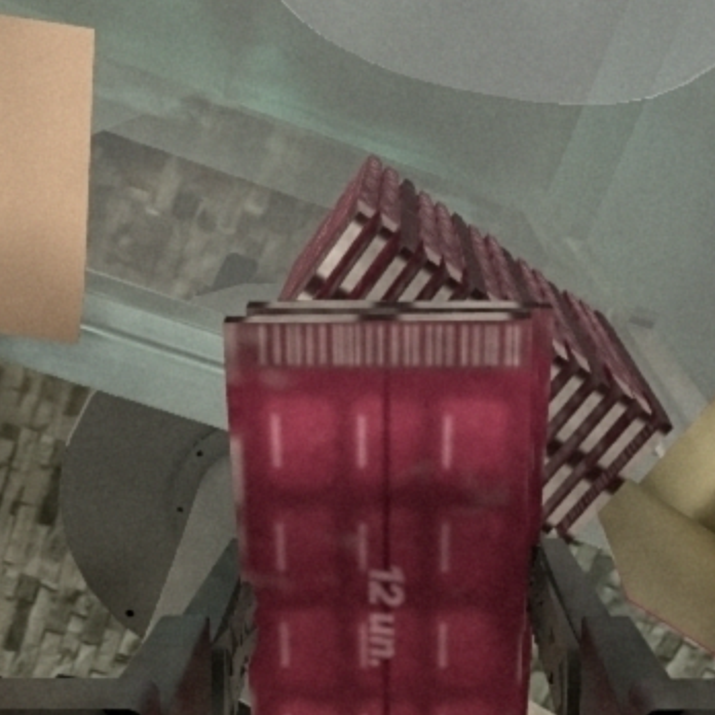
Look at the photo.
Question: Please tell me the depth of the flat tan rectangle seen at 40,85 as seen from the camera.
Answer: Somewhere near 327 mm.

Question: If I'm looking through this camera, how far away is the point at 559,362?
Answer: It's 251 mm away.

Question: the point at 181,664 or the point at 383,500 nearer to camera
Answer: The point at 181,664 is closer.

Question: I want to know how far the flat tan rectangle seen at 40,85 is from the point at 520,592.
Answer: That's roughly 265 mm.

